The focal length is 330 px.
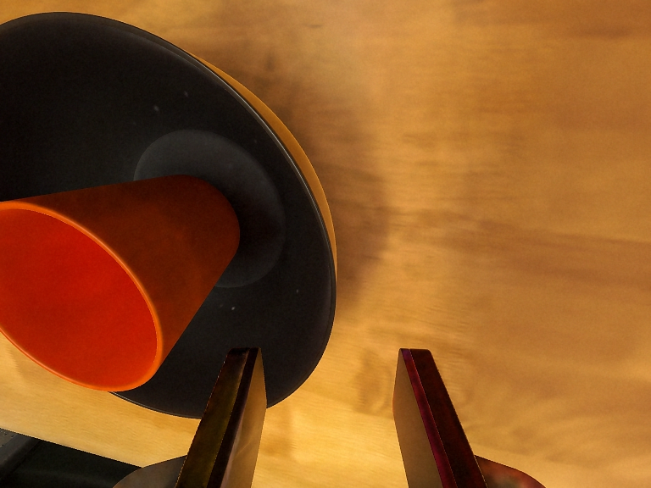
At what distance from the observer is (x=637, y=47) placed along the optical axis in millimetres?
122

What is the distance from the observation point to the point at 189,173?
178mm

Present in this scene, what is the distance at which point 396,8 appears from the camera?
0.133 metres

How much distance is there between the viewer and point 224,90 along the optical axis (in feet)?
0.440

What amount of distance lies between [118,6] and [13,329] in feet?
0.491

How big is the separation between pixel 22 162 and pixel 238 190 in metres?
0.099

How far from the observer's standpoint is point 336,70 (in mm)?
147

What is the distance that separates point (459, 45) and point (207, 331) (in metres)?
0.195

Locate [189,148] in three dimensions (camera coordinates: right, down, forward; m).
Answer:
(-0.070, -0.049, 0.172)

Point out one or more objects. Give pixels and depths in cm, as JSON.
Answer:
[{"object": "orange cup", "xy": [121, 260], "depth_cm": 10.0}]

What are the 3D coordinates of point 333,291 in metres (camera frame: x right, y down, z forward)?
(0.003, 0.016, 0.115)

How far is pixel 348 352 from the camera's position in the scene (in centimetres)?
21.4

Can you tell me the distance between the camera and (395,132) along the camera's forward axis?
0.501 ft

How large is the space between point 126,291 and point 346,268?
0.375ft

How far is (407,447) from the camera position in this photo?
7.2 cm

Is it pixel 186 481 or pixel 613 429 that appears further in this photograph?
pixel 613 429

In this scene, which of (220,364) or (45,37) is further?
(220,364)

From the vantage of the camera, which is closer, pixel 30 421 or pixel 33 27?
pixel 33 27
